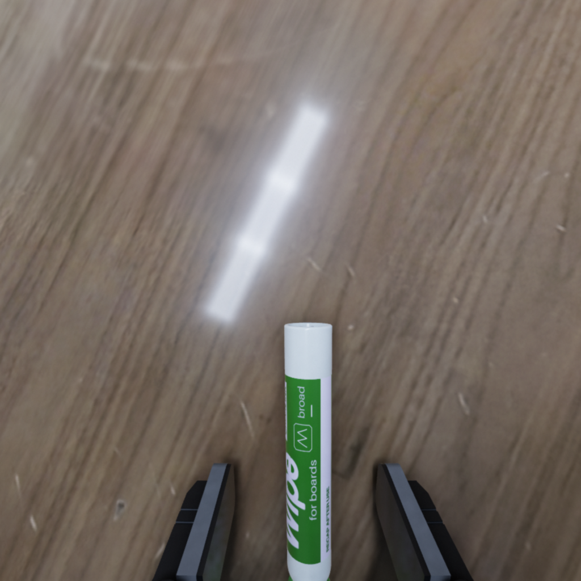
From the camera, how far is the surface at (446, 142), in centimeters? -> 12.3 centimeters.
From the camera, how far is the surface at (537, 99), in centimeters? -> 12.3 centimeters.
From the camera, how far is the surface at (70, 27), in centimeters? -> 12.5 centimeters.
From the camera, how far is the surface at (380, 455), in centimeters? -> 12.0 centimeters.
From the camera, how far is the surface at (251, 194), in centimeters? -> 12.3 centimeters.
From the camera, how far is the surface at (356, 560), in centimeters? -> 11.9 centimeters.
